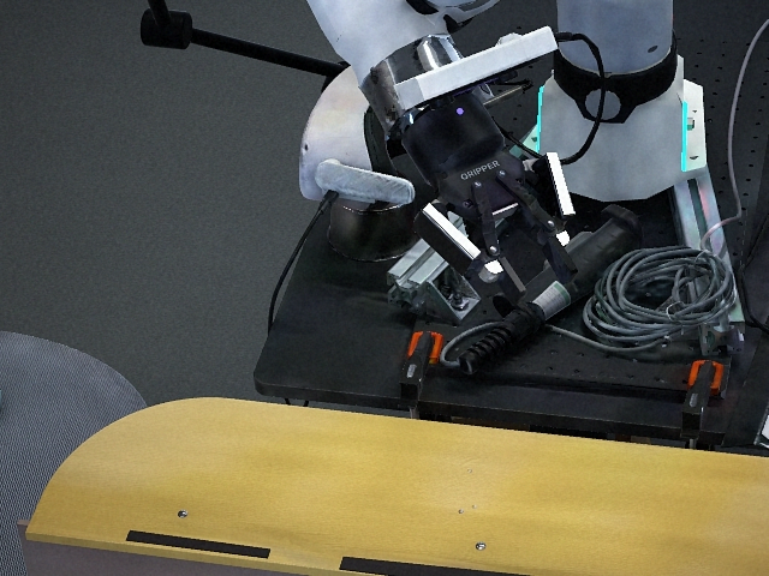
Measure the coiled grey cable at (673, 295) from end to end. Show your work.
True span ≈ 13.9 cm
Opposite edges: (592, 295), (736, 295)
Apparent span = 736 − 592 = 144 px
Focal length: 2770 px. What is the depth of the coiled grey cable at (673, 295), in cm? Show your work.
Distance = focal length × true span ÷ apparent span = 2770 × 13.9 ÷ 144 = 267.4 cm
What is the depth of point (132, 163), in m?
4.094
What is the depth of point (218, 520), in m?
2.053
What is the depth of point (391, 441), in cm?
211.5
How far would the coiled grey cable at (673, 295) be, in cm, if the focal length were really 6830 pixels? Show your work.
Distance = focal length × true span ÷ apparent span = 6830 × 13.9 ÷ 144 = 659.3 cm
